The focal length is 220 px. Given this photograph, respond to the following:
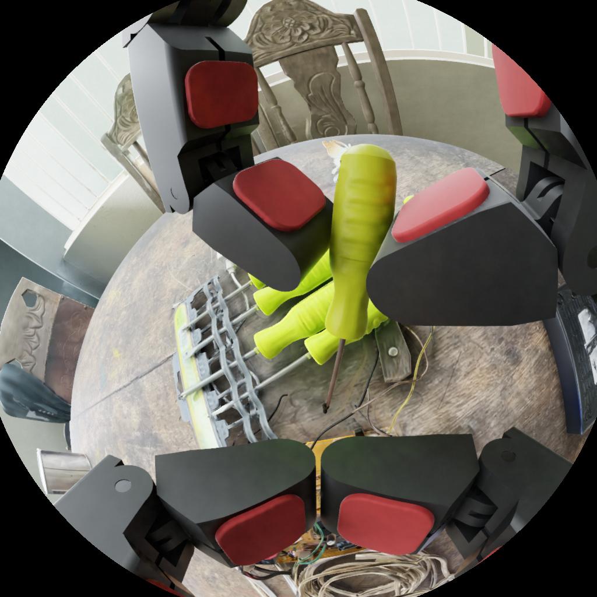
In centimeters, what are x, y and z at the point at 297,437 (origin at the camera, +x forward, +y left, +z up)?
(16.0, 0.1, -11.6)

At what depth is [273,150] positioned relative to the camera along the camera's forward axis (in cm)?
38.0

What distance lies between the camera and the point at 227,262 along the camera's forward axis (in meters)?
0.245

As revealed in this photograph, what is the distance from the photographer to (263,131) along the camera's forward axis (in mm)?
497

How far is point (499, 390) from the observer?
0.378 ft

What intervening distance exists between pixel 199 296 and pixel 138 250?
315mm

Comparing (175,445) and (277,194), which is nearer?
(277,194)

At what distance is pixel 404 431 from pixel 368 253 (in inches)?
5.63

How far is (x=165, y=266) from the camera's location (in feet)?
1.092

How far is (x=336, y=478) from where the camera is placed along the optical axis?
0.049 metres

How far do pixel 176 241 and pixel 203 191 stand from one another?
0.350 m

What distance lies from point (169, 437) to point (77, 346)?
2.352ft

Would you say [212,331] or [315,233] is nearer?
[315,233]

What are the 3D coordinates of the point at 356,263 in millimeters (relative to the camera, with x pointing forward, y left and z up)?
(79, -21, 13)

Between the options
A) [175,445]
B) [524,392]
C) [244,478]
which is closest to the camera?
[244,478]

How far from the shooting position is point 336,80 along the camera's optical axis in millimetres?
388

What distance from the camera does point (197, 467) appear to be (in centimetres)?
5.2

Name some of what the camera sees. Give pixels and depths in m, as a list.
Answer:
- large screwdriver (295,327): 0.165 m
- grey screwdriver rack (198,414): 0.169 m
- green screwdriver (354,207): 0.071 m
- chair (313,70): 0.363 m
